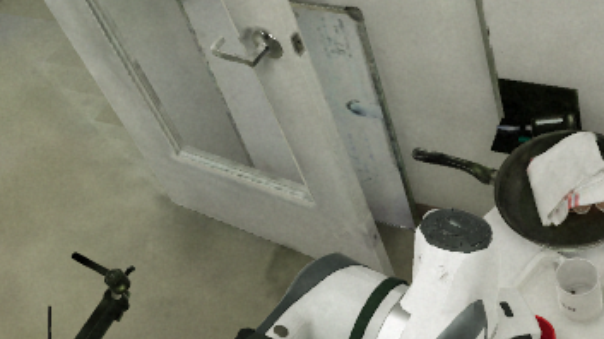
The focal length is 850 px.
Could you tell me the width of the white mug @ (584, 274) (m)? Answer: 0.08
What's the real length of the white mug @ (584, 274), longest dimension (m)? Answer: 0.12
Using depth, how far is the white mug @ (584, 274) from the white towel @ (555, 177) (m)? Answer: 0.23
